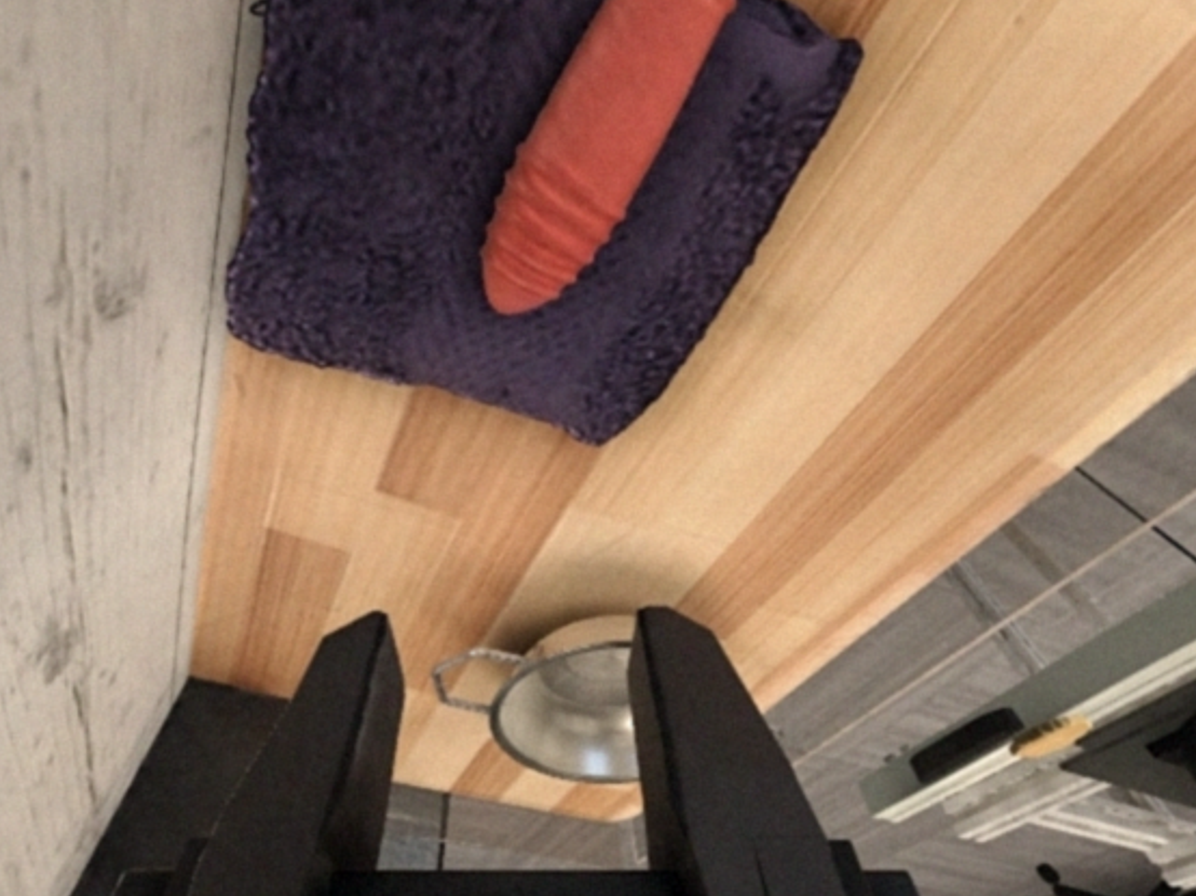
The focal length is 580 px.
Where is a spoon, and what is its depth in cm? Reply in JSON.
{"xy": [596, 150], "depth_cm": 10.7}
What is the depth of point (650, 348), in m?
0.146
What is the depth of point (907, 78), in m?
0.121
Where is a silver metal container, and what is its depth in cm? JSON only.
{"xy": [551, 711], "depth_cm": 25.0}
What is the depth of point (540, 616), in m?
0.228
